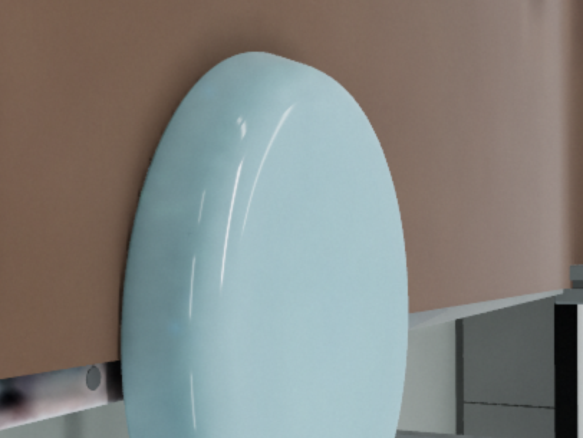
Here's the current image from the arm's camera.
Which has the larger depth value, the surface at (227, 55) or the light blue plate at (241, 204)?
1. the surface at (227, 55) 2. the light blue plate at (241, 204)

1

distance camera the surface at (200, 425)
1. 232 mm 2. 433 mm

1

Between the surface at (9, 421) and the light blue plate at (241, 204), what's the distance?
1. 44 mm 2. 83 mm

2

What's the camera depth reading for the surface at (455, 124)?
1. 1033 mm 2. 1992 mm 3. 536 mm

3

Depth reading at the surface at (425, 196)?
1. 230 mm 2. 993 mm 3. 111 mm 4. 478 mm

4

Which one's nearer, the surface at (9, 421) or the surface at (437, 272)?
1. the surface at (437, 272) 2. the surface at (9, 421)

2

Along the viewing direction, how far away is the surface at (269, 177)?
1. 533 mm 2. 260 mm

2

